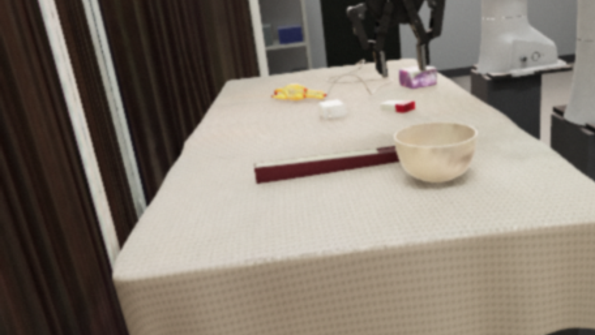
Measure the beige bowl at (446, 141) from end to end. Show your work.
True span ≈ 10.5 cm
Endpoints: (396, 152), (474, 152)
Apparent span = 474 - 396 = 78 px
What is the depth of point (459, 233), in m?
0.60
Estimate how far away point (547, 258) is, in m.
0.62
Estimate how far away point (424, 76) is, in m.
1.31
